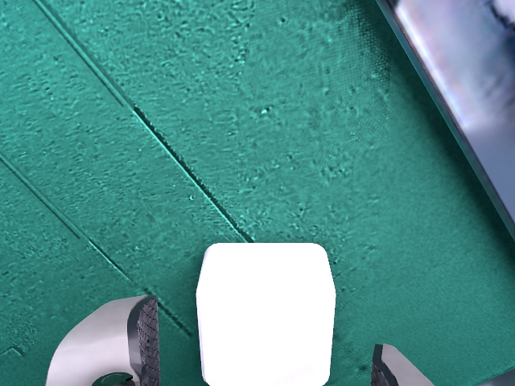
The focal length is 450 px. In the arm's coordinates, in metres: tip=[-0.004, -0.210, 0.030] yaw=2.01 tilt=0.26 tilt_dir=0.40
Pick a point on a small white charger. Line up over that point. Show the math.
Small white charger: at (256, 326)
Spot straight below the gripper: (264, 331)
Error right in the picture ≈ -0.002 m
Error up in the picture ≈ 0.002 m
Picture right, in the arm's axes = (cos(yaw), sin(yaw)) = (cos(2.01), sin(2.01)) = (-0.425, 0.905)
Picture up, in the arm's axes = (-sin(yaw), cos(yaw)) = (-0.905, -0.425)
Move = error right × picture right + error up × picture up = -0.002 × (-0.425, 0.905) + 0.002 × (-0.905, -0.425) = (-0.001, -0.003) m
New position = tip + move = (-0.004, -0.210) + (-0.001, -0.003) = (-0.005, -0.213) m
Length of the move = √((-0.001)² + (-0.003)²) = 0.003 m
Already lined up (within 0.02 m)? 0.003 < 0.02, so yes
